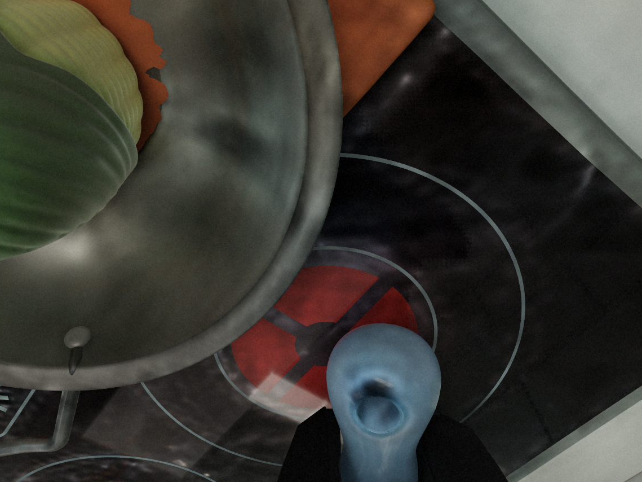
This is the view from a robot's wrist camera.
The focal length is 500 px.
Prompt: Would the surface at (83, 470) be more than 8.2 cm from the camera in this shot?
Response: Yes.

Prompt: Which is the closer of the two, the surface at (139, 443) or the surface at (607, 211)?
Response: I'd say the surface at (607, 211).

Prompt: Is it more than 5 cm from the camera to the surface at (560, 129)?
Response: Yes.

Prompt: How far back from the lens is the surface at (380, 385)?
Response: 9.1 cm, roughly.

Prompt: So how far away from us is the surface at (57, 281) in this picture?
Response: Depth: 10.0 cm.

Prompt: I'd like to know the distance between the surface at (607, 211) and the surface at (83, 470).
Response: Around 17.0 cm.

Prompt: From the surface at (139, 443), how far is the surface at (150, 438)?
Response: The distance is about 0.4 cm.

